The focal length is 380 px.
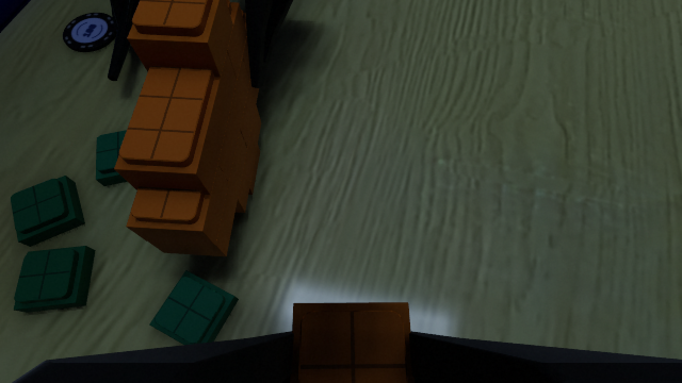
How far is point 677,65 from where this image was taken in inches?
11.26

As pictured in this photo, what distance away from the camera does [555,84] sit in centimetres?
27.7

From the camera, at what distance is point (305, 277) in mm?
216

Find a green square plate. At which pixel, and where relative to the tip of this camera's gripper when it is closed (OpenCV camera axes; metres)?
[204, 315], offset (-0.072, 0.015, 0.081)

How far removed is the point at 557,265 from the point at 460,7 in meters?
0.21

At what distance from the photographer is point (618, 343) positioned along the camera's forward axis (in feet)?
0.66

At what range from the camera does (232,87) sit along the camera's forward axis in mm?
184

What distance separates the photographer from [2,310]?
20.8 centimetres

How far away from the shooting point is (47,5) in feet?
1.02

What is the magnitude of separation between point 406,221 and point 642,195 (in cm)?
15.1

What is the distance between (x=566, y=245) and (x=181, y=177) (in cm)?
21.3

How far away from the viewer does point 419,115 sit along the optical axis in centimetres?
26.5

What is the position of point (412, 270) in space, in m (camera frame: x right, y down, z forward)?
(0.041, 0.045, 0.218)

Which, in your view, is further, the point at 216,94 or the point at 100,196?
the point at 100,196

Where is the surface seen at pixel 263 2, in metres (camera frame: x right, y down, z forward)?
(-0.039, -0.096, 0.194)

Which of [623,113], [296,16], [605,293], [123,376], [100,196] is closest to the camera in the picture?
[123,376]

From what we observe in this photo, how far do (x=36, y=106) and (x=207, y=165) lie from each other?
199mm

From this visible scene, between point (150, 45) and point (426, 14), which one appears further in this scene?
point (426, 14)
